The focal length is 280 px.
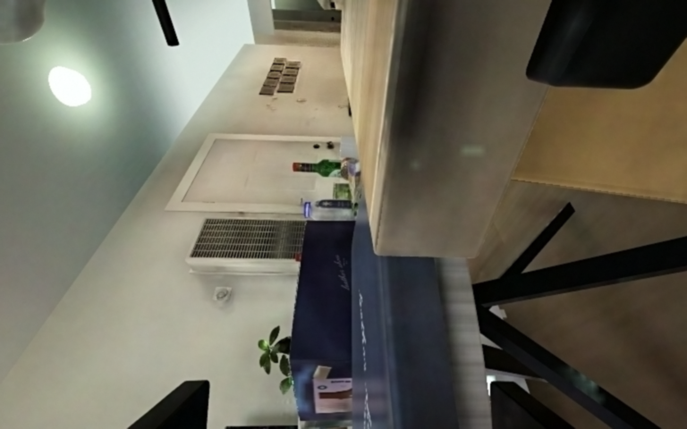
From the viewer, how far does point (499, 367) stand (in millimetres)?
634

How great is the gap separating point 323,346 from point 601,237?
0.922 m

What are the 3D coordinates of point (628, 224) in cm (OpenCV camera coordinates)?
(78.0, 2.8, 75.5)

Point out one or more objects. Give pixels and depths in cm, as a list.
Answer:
- green sauce bottle [329,170]: 75.5 cm
- potted plant [284,348]: 121.1 cm

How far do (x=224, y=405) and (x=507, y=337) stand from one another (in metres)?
1.393

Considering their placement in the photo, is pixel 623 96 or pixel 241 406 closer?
pixel 623 96

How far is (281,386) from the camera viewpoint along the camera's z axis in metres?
1.169

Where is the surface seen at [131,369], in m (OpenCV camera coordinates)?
(-1.108, 0.809, 1.439)

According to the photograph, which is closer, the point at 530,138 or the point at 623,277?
the point at 530,138

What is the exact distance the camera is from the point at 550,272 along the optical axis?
0.590 meters

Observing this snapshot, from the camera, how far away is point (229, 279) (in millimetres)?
1807

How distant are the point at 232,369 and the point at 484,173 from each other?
1741mm

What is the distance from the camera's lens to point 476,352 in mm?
143

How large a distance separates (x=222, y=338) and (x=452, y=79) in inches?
71.64

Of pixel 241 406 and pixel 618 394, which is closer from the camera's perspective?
pixel 618 394

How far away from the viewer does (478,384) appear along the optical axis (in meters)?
0.138

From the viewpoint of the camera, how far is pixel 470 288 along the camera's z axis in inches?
6.14

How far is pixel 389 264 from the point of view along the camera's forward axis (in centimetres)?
14.8
